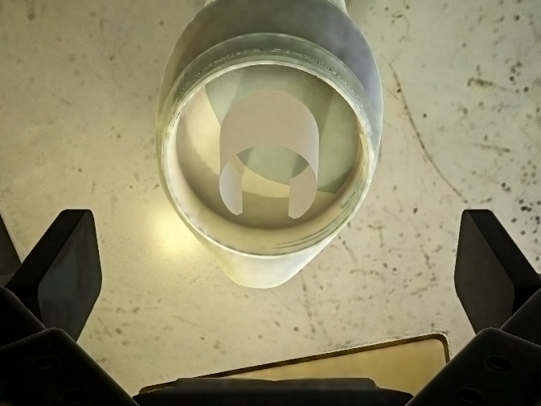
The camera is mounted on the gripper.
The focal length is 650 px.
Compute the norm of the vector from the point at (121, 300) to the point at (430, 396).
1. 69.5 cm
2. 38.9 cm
2.
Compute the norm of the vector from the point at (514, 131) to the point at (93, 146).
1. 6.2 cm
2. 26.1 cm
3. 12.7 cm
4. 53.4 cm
2.
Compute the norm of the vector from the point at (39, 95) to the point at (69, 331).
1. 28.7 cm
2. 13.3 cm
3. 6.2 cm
1.
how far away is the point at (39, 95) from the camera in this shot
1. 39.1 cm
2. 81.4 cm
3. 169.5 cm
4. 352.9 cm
1.
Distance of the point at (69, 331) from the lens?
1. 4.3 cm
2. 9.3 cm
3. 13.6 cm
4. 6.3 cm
3.
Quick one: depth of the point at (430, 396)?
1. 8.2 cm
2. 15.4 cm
1.
